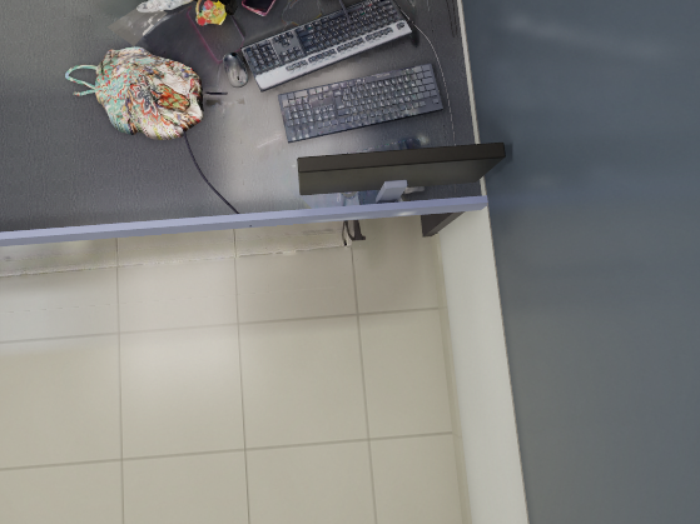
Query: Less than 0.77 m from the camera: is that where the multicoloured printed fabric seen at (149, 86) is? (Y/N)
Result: N
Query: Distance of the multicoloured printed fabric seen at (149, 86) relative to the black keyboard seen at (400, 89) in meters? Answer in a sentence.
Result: It's about 0.69 m.
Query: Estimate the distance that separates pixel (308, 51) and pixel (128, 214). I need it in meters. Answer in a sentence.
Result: It's about 0.67 m.
